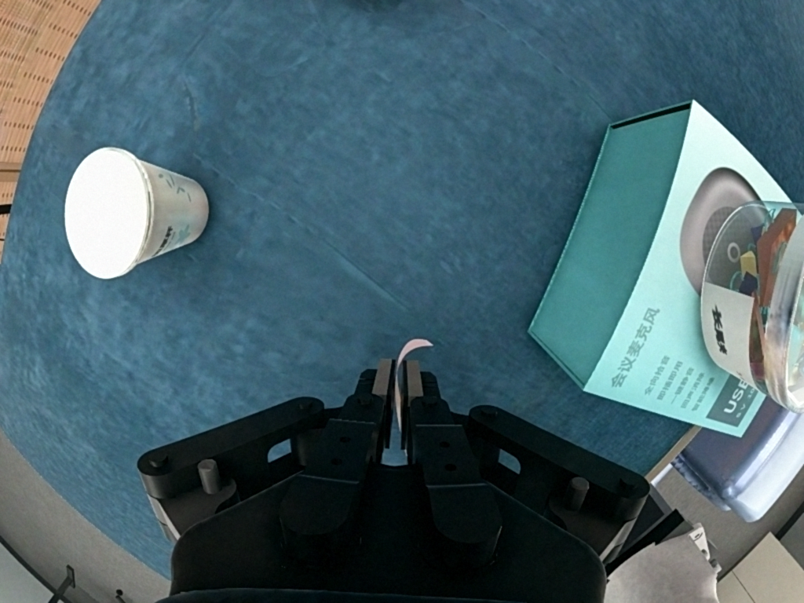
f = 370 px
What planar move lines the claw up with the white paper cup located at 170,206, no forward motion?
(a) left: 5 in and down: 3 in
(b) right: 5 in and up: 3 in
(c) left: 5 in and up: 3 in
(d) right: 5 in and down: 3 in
c

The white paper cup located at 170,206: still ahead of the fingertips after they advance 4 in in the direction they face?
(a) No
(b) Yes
a

